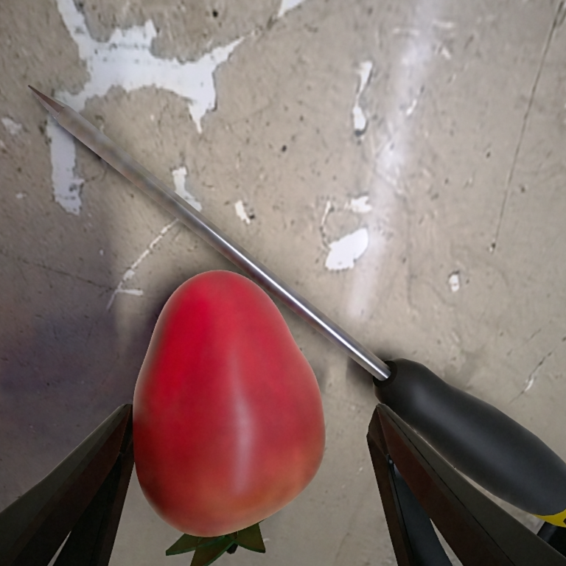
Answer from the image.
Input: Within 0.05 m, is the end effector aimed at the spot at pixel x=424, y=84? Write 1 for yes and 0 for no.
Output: 0
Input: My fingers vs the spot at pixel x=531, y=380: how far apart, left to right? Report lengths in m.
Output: 0.117 m to the right.
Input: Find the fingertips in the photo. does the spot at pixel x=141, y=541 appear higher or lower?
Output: Lower.
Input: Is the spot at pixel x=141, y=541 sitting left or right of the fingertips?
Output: Left.
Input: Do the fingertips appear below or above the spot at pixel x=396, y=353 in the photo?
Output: Below.
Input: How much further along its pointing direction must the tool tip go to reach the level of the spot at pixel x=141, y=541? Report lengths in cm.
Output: About 0.6 cm.
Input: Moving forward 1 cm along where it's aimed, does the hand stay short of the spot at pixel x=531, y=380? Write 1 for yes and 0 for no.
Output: 1
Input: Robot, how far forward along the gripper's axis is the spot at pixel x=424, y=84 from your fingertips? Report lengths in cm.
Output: About 4.1 cm.
